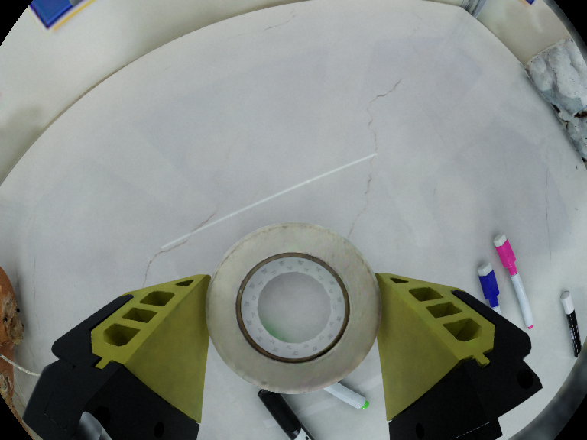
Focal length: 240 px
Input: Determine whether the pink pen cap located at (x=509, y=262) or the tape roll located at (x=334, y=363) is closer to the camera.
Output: the tape roll
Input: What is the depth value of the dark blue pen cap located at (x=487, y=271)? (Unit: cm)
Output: 14.9 cm
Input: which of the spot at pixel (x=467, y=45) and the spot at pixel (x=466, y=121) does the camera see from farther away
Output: the spot at pixel (x=467, y=45)
